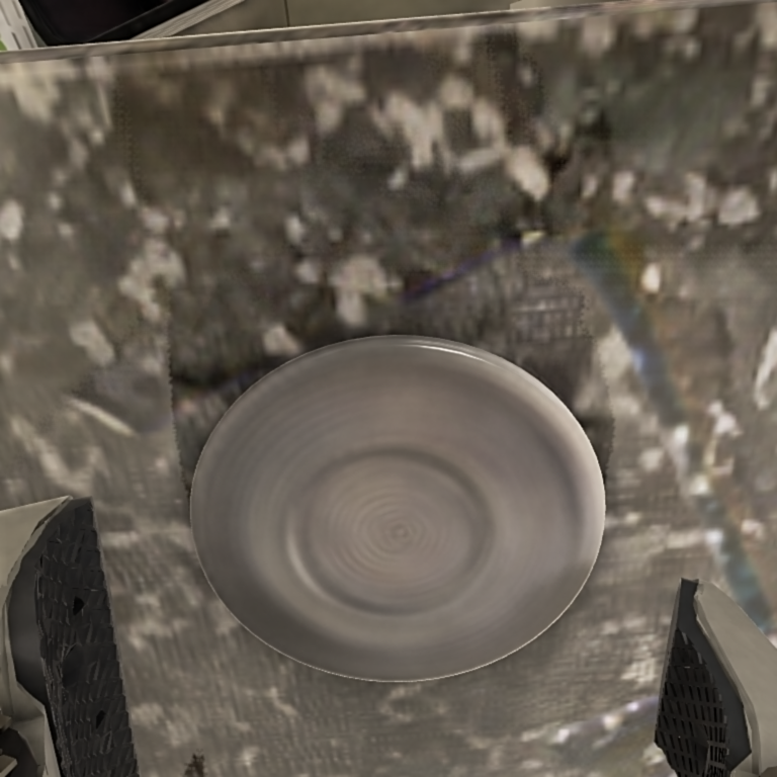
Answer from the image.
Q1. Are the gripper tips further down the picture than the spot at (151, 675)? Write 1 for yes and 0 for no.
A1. 0.

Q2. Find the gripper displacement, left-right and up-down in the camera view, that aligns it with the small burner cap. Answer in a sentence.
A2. Adjust 0.6 cm right and 0.5 cm up.

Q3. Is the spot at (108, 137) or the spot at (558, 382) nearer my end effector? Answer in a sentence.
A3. The spot at (558, 382) — that one's closer.

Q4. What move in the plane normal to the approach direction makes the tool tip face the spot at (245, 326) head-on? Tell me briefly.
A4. 2.4 cm left and 4.2 cm up.

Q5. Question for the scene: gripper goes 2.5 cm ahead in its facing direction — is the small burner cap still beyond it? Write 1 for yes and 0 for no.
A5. 0

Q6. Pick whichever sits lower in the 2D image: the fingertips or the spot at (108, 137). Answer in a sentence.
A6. In the 2D image, the fingertips appear lower than the spot at (108, 137).

